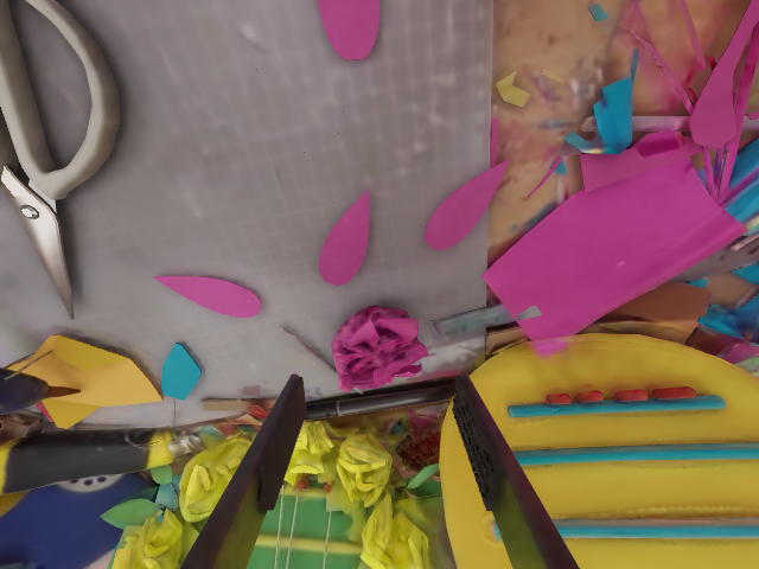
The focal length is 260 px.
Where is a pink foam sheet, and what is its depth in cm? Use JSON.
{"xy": [625, 261], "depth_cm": 17.2}
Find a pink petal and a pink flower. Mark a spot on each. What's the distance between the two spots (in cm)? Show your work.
Pink petal: pixel (348, 259), depth ≈ 16.4 cm
Pink flower: pixel (374, 365), depth ≈ 17.1 cm
Gap across the image ≈ 7.2 cm
Depth gap = 17.1 - 16.4 = 0.7 cm
Total distance = sqrt(gap across the image^2 + depth gap^2) = sqrt(7.2^2 + 0.7^2) = 7.2 cm
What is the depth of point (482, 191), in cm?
15.1
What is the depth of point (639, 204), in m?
0.157
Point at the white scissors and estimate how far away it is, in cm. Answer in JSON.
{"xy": [46, 240], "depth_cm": 14.1}
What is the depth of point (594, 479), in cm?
15.9
